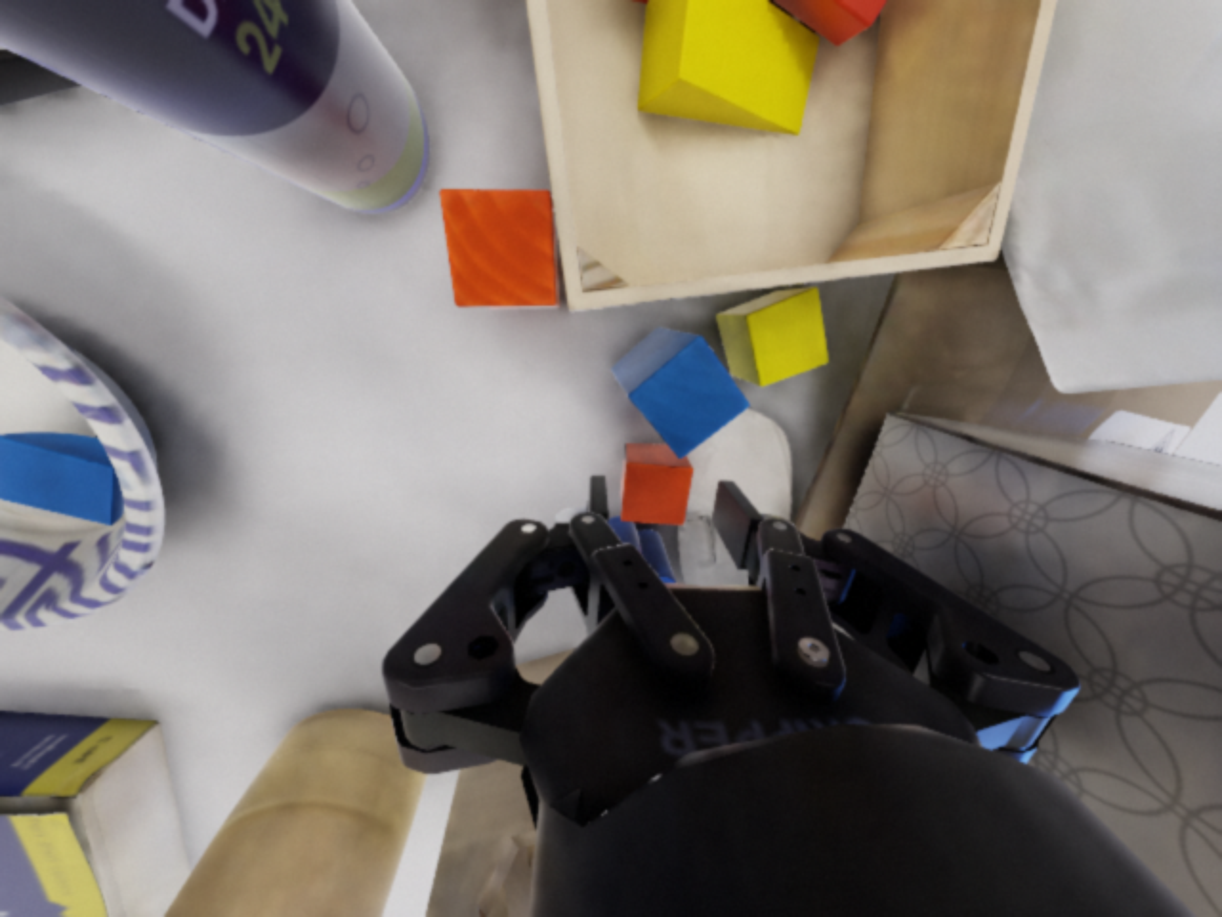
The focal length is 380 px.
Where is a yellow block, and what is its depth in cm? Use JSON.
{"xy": [772, 350], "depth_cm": 15.0}
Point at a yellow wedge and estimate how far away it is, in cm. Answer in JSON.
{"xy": [743, 48], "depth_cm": 12.6}
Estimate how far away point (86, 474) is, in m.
0.152
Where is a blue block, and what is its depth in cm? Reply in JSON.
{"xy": [669, 390], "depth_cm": 12.2}
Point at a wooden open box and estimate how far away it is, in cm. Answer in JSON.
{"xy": [716, 209], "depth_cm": 15.5}
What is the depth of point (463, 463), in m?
0.187
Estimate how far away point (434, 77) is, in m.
0.135
